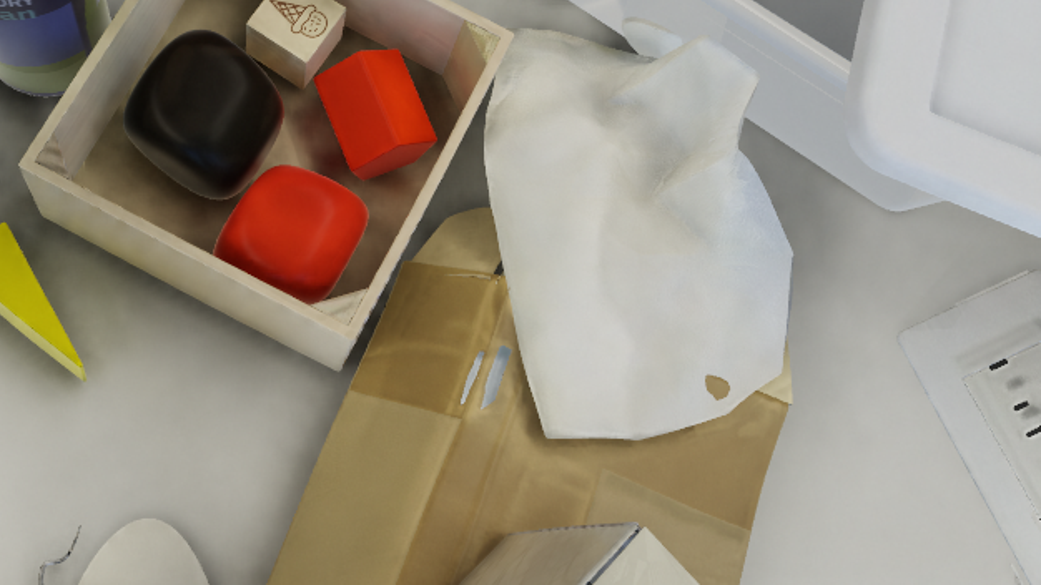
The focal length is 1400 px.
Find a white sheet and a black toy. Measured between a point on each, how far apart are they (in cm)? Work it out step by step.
White sheet: at (627, 193), depth ≈ 51.1 cm
Black toy: at (231, 105), depth ≈ 50.7 cm
Gap across the image ≈ 14.8 cm
Depth gap = 51.1 - 50.7 = 0.4 cm
Distance = √(gap across the image² + depth gap²) = √(14.8² + 0.4²) = 14.8 cm
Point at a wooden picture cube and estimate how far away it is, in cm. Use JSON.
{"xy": [305, 29], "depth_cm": 53.9}
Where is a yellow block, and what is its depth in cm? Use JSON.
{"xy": [25, 304], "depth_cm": 50.1}
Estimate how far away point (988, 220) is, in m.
0.584
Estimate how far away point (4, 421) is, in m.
0.516
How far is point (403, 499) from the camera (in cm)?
47.4
